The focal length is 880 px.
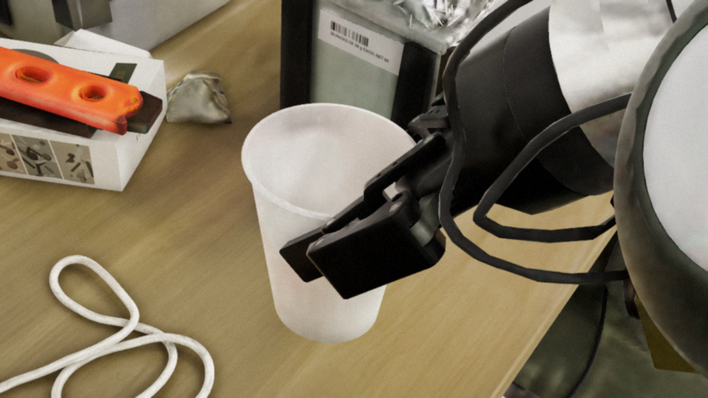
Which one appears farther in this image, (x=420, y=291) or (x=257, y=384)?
(x=420, y=291)

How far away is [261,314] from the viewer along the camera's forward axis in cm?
65.3

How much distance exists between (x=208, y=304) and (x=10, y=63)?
0.256m

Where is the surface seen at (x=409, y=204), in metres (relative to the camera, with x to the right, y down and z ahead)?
(0.022, 0.002, 0.342)

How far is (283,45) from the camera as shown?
65.0 centimetres

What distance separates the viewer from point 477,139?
343 millimetres

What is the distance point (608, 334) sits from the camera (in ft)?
5.016

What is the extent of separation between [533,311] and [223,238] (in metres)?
0.250

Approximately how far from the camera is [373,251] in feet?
1.156

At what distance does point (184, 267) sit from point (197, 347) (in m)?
0.087

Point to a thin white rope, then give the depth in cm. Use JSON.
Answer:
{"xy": [86, 356], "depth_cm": 60.4}

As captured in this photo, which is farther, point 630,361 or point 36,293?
point 630,361

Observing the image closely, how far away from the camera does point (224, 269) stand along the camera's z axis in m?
0.681

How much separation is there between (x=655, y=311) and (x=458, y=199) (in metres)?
0.172

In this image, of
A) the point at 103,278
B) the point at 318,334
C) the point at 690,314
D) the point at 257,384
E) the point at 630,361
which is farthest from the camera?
the point at 630,361

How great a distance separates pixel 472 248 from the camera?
0.314 metres

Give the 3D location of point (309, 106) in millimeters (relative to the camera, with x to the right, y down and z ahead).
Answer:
(-23, -49, 462)

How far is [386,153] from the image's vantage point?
46.5 cm
